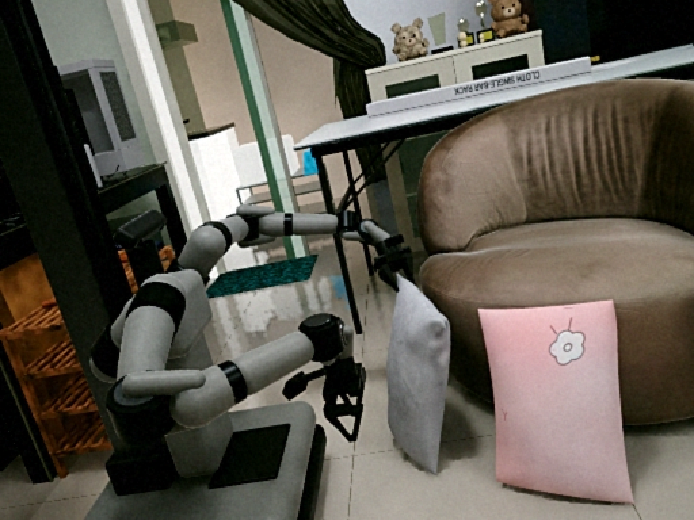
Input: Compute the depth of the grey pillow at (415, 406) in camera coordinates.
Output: 4.6ft.
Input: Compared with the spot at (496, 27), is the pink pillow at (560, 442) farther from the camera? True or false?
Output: False.
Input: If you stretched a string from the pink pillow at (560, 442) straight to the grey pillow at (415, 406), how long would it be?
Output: 1.1ft.
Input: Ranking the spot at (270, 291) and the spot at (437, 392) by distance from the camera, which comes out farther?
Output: The spot at (270, 291).
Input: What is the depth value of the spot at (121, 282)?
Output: 4.1ft.
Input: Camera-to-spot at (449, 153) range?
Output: 6.0ft.
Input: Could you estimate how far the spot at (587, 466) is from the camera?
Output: 4.0ft.
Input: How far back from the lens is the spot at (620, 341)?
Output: 4.3ft.
